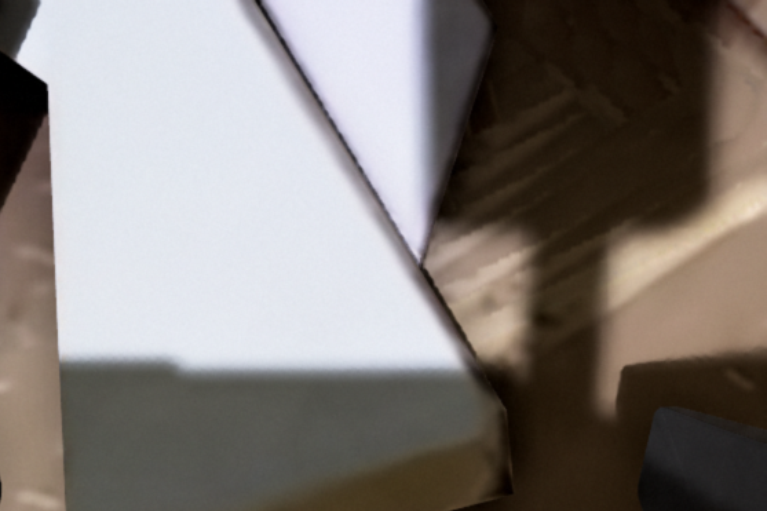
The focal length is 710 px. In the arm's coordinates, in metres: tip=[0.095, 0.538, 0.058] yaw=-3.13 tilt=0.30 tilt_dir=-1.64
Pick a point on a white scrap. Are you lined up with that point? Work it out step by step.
White scrap: at (170, 150)
Going straight down, the gripper lands at: (318, 407)
Gap right in the image ≈ -0.023 m
Gap up in the image ≈ 0.040 m
Image right, in the arm's axes = (cos(yaw), sin(yaw)) = (cos(-3.13), sin(-3.13)) = (-1.000, -0.012)
Image up, in the arm's axes = (-sin(yaw), cos(yaw)) = (0.012, -1.000)
Move = gap right × image right + gap up × image up = -0.023 × (-1.000, -0.012) + 0.040 × (0.012, -1.000) = (0.023, -0.040) m
Goal = tip + move = (0.095, 0.538) + (0.023, -0.040) = (0.118, 0.498) m
Length of the move = √(0.023² + (-0.040)²) = 0.046 m
Lined up (within 0.02 m)? 0.046 ≥ 0.02, so no
